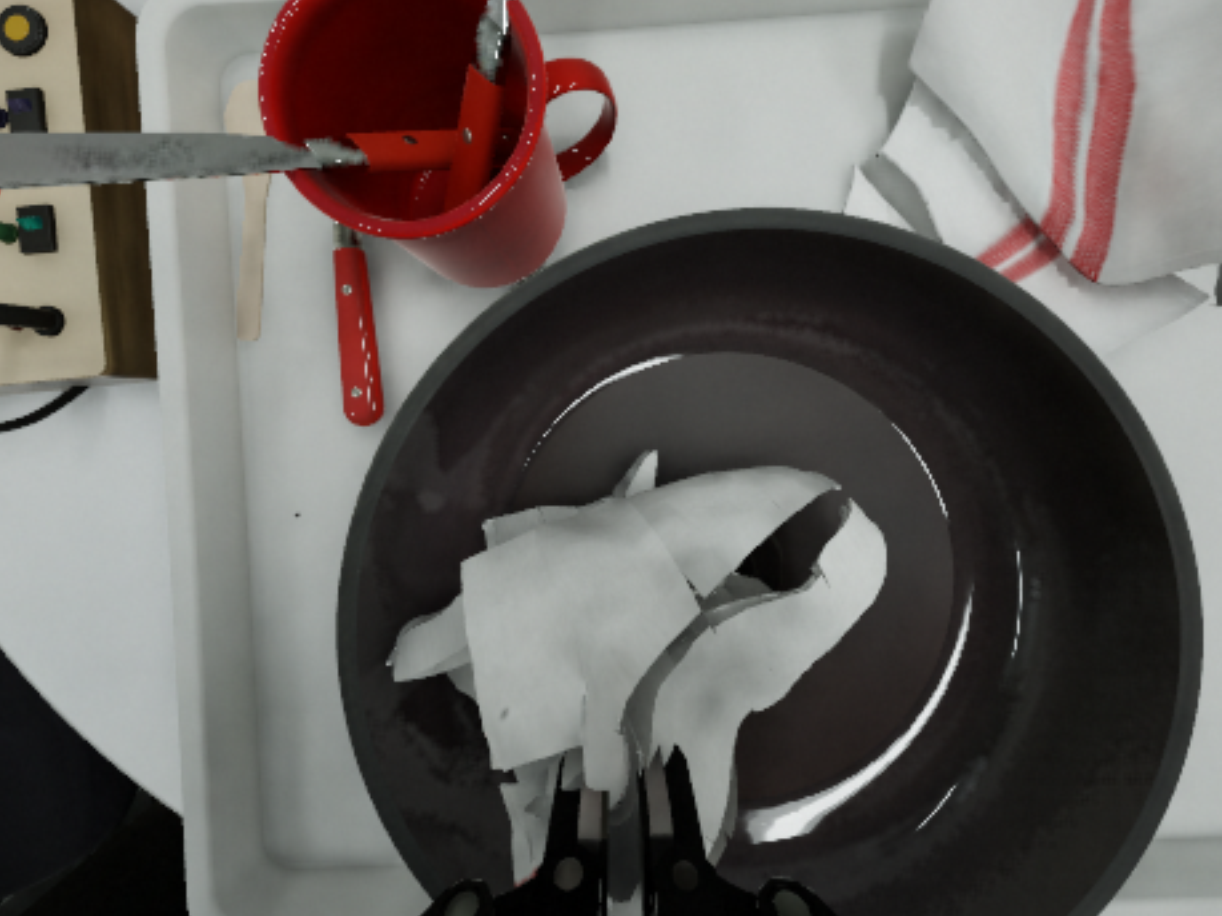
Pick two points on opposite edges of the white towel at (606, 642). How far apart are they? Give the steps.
Physical size ≈ 11.4 cm
Opposite edges: (467, 559), (739, 722)
Apparent size = sqrt((739 - 467)^2 + (722 - 559)^2) = 317 px
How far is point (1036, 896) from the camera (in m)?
0.151
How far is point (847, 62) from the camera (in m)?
0.200
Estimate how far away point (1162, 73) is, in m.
0.159
